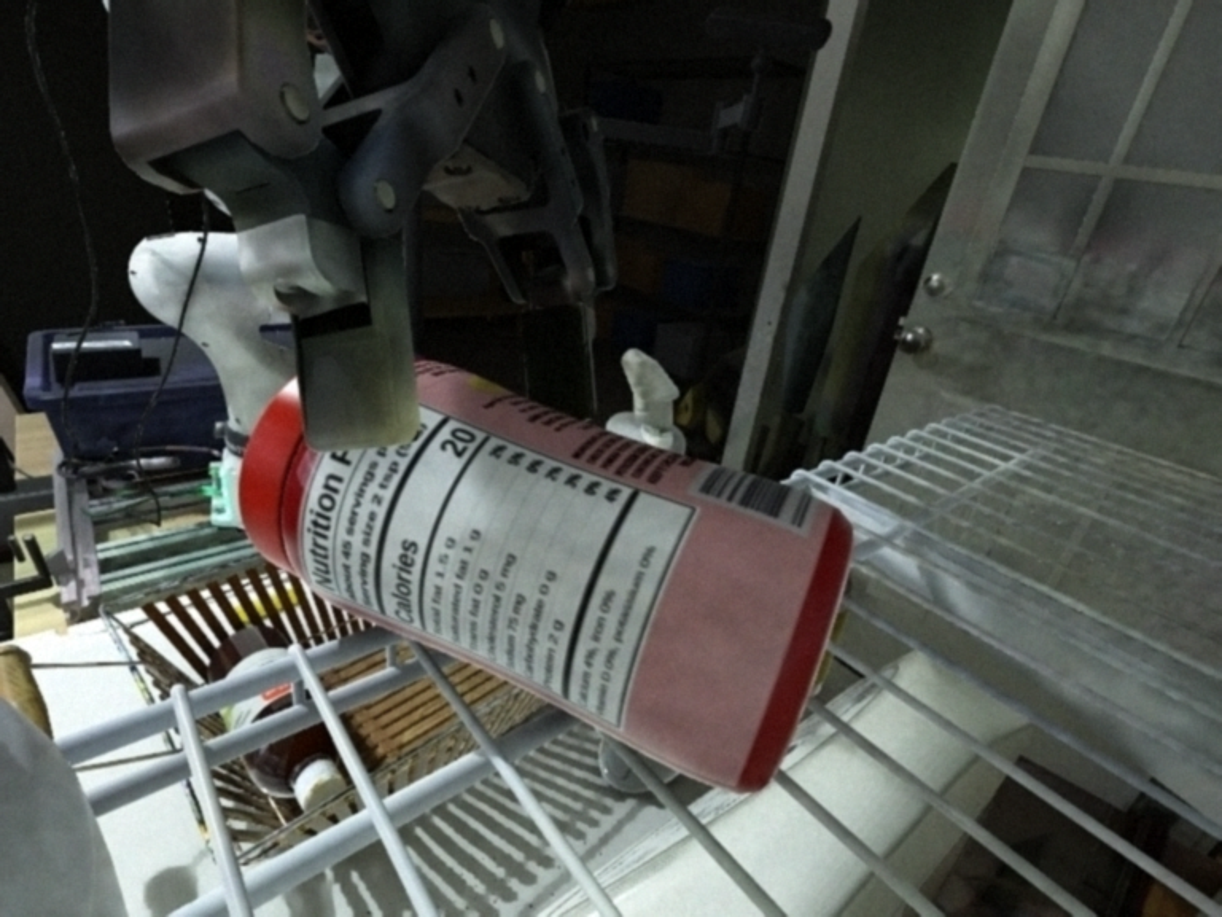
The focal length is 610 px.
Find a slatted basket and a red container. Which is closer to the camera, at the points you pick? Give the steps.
Slatted basket: at (18, 659), depth ≈ 34.2 cm
Red container: at (648, 581), depth ≈ 11.1 cm
Compare the depths: 11.1 < 34.2
Closer: red container
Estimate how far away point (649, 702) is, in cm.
11.1
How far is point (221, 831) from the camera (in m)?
0.11
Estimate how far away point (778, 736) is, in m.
0.10
